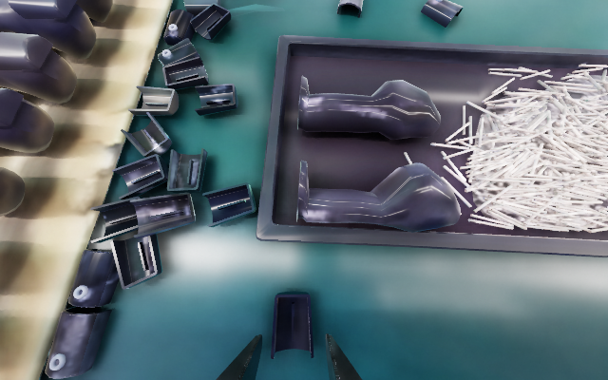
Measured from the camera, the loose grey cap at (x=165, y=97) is 14 cm away.
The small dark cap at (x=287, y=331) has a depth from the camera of 10 cm.
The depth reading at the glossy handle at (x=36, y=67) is 10 cm.
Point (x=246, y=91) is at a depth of 14 cm.
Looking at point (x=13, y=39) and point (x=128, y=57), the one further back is point (x=128, y=57).
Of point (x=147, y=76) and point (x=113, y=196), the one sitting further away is point (x=147, y=76).
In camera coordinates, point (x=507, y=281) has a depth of 11 cm.
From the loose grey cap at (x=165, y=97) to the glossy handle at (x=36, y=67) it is 6 cm.
